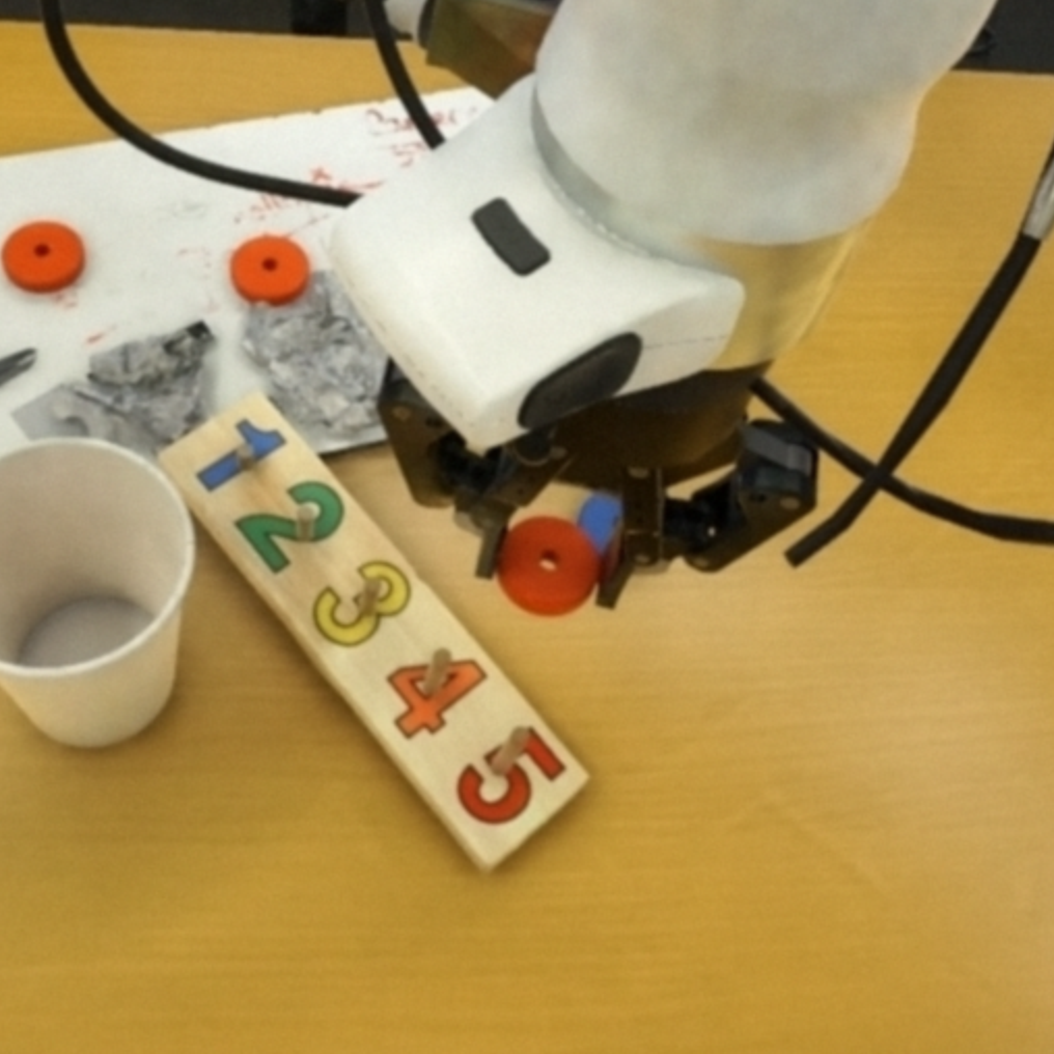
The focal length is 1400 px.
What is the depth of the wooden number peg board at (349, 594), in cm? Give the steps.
Physical size ~ 21.5 cm
Edge pixels: (209, 421), (538, 827)
Size in pixels = sqrt((538 - 209)**2 + (827 - 421)**2) = 523 px
Distance from the camera = focal length * physical size / size in pixels = 1400 * 21.5 / 523 = 57.6 cm
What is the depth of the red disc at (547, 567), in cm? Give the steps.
Physical size ~ 3.7 cm
Edge pixels: (547, 517), (547, 616)
Size in pixels = 616 - 517 = 99 px
Distance from the camera = focal length * physical size / size in pixels = 1400 * 3.7 / 99 = 52.3 cm
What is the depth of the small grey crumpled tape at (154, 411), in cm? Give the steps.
Physical size ~ 6.5 cm
Edge pixels: (50, 412), (202, 379)
Size in pixels = sqrt((202 - 50)**2 + (412 - 379)**2) = 156 px
Distance from the camera = focal length * physical size / size in pixels = 1400 * 6.5 / 156 = 58.3 cm
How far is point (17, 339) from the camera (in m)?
0.632
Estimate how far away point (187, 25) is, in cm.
217.4
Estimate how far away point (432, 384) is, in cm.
30.6
